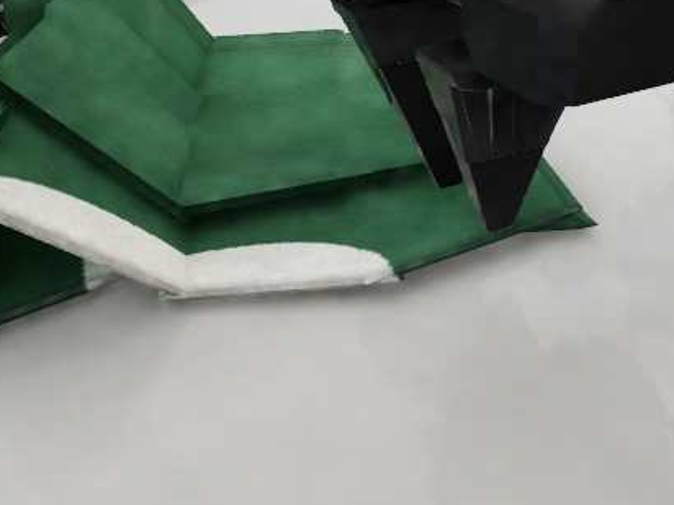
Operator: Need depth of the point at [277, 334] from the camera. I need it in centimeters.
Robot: 25.1 cm
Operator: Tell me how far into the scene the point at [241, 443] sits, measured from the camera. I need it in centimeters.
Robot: 21.2 cm
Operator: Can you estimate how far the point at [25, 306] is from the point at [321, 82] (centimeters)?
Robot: 21.2 cm
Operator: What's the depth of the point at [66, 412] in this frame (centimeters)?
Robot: 23.5 cm
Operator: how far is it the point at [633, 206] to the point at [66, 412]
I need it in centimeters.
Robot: 21.1 cm
